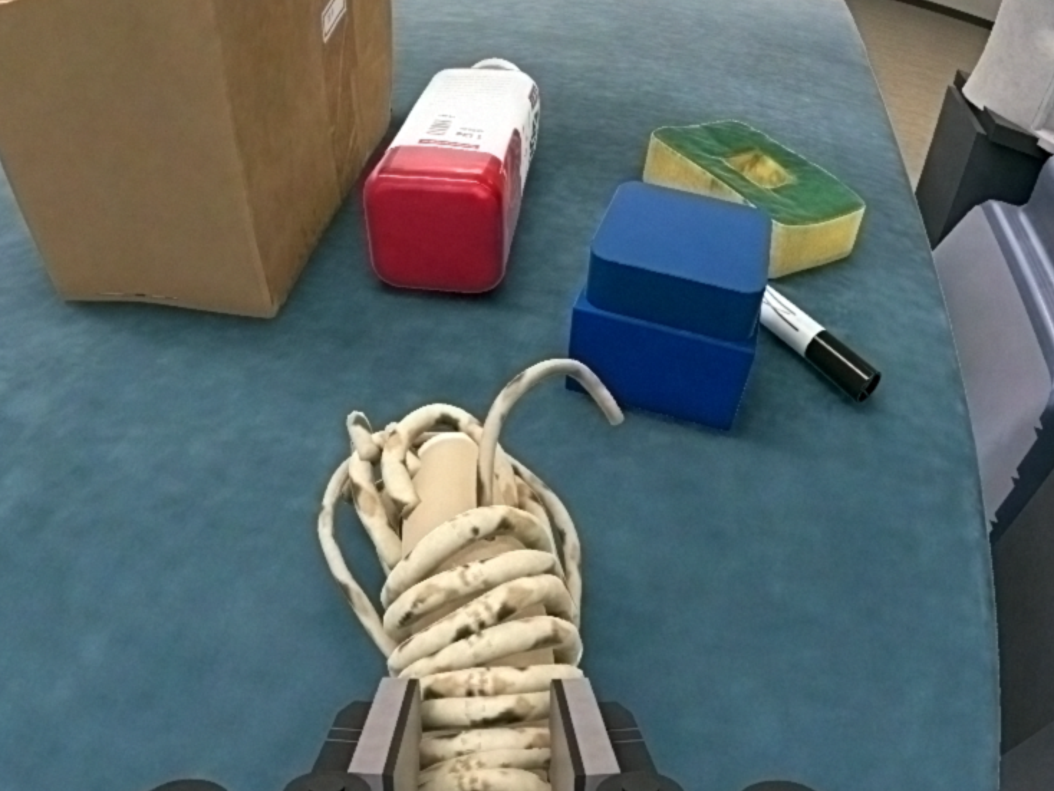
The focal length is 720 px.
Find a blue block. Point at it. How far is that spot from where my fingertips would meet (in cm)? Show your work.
Where the fingertips would meet: pixel (484, 739), depth ~ 12.2 cm
Blue block: pixel (661, 296), depth ~ 23.1 cm
Forward = object depth - fingertip depth = 23.1 - 12.2 = 10.9 cm
Right of the fingertips ~ 5.7 cm
Down from the fingertips ~ -9.5 cm
Total distance = sqrt(forward**2 + right**2 + down**2) = sqrt(10.9**2 + 5.7**2 + (-9.5)**2) = 15.5 cm
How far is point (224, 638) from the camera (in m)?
0.197
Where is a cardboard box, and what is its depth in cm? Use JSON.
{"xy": [252, 94], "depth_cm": 25.0}
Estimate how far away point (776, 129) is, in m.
0.467
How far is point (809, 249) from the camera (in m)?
0.326
